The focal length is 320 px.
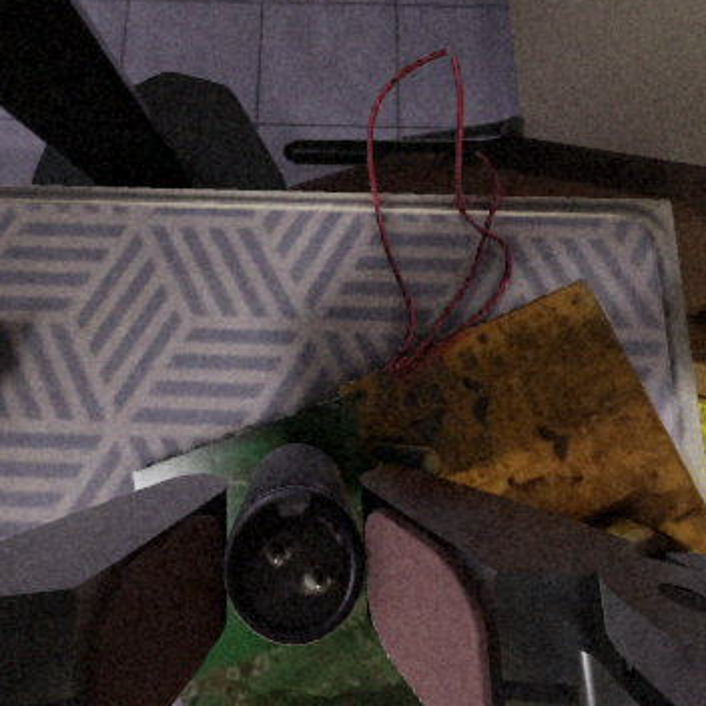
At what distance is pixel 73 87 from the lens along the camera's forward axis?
290 mm

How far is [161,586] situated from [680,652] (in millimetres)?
75

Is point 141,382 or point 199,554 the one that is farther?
point 141,382

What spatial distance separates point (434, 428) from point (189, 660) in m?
0.10

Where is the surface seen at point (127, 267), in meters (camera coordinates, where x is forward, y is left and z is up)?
(0.125, 0.105, 0.042)

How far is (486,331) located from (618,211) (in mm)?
91

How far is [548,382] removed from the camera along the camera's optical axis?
0.16 m

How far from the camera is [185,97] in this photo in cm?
60.9

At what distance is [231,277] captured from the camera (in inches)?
5.26

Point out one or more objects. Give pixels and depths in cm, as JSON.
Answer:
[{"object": "large black capacitor", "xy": [279, 552], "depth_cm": 7.9}, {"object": "folded black stand", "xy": [323, 151], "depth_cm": 37.3}]

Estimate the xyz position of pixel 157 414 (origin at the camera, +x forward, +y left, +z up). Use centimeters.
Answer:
(13.0, 8.7, -2.3)

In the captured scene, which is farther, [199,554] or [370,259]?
[370,259]

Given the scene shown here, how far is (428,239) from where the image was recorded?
149mm

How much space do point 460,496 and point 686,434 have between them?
0.470 ft

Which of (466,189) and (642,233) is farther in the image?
(466,189)

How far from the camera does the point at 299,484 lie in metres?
0.09

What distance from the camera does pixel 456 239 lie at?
15.1 cm

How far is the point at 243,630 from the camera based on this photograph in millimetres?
134
